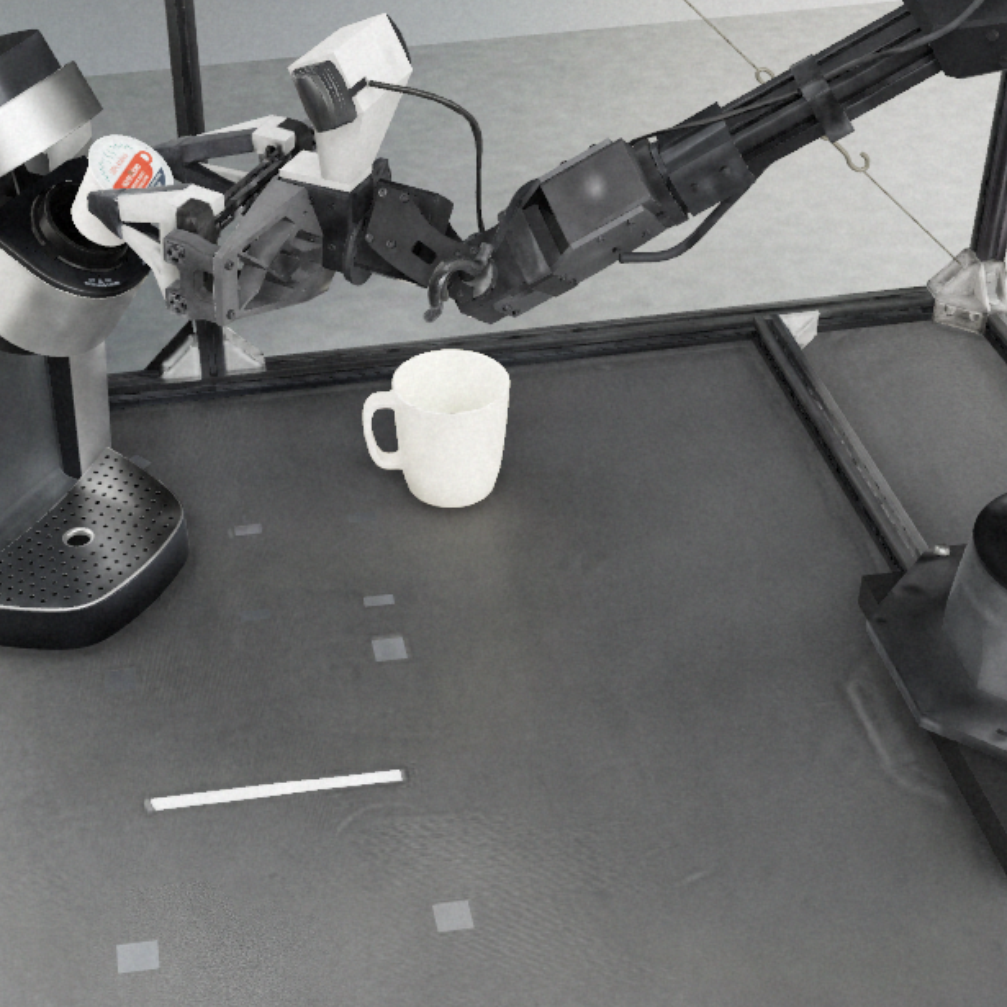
check: width of the white cup < 0.6ft? -> yep
Find the distance between the white cup and the camera. (in feet) No need to be exact. Answer in a sentence. -> The camera is separated from the white cup by 4ft.
